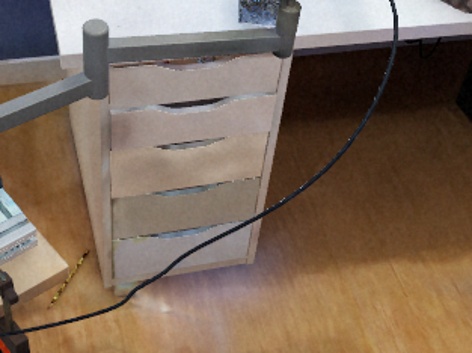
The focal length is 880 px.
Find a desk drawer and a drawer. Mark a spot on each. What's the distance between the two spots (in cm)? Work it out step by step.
Desk drawer: pixel (125, 121), depth ≈ 164.4 cm
Drawer: pixel (139, 162), depth ≈ 174.9 cm
Offset in the image plane ≈ 7.5 cm
Depth offset = 174.9 − 164.4 = 10.5 cm
Distance = √(offset in the image plane² + depth offset²) = √(7.5² + 10.5²) = 12.9 cm
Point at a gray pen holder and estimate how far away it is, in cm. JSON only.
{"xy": [252, 17], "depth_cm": 156.9}
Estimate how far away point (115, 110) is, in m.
1.625
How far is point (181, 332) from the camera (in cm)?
199.6
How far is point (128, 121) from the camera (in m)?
1.646
